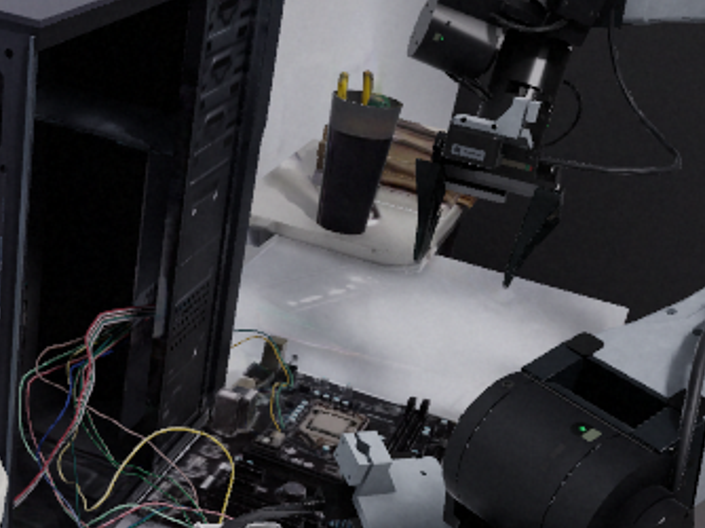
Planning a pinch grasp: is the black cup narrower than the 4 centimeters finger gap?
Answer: No.
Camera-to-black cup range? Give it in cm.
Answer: 156
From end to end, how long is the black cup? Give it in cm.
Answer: 16
